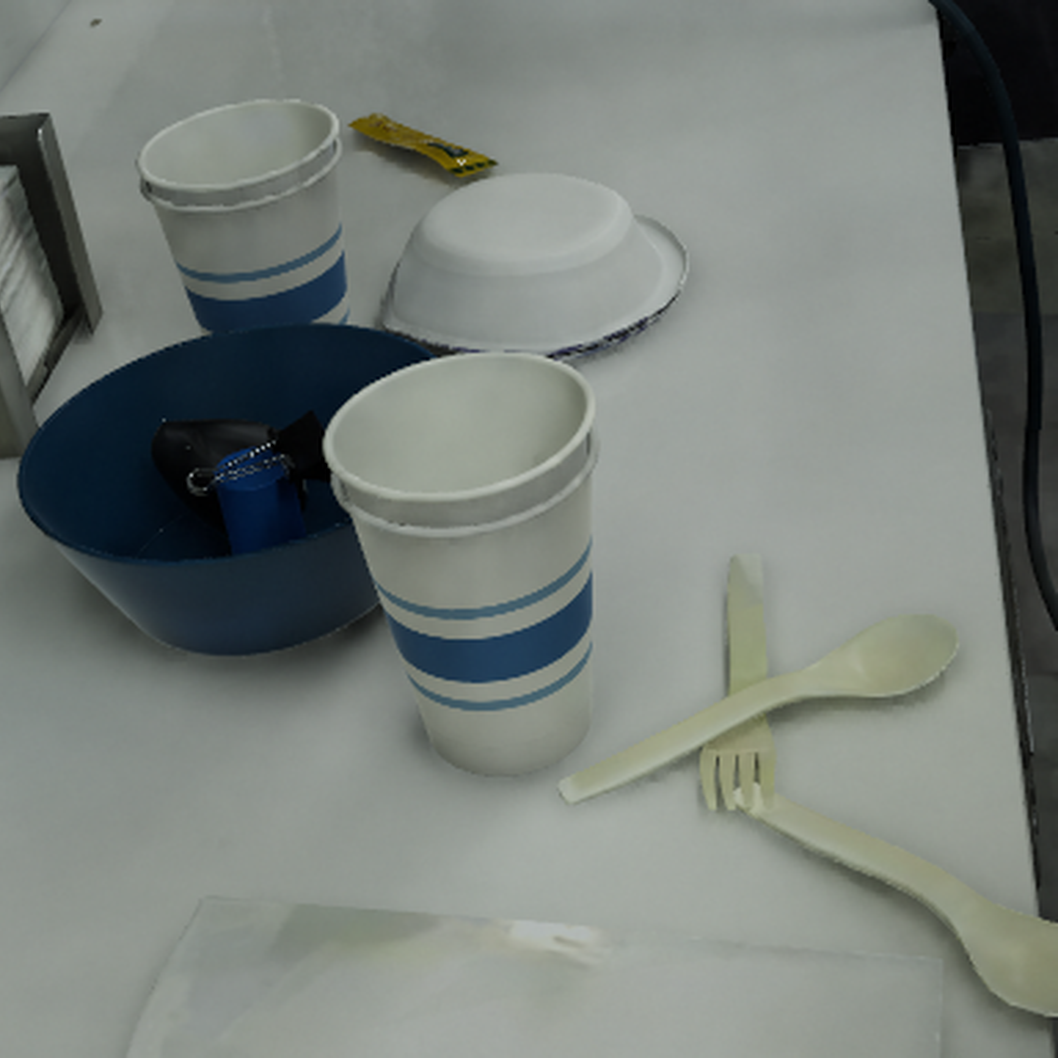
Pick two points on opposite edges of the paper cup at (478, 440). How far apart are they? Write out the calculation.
Actual size: about 8.7 cm
Edges: (323, 440), (586, 440)
Size in the image = 586 - 323 = 263 px
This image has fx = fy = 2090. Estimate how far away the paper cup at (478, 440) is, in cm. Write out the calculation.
Depth = focal length * actual size / size in the image = 2090 * 8.7 / 263 = 69.1 cm
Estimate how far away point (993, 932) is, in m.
0.62
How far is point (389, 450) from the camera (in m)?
0.72
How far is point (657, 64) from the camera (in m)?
1.22
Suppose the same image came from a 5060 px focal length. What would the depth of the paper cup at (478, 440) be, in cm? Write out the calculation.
Depth = focal length * actual size / size in the image = 5060 * 8.7 / 263 = 167.4 cm
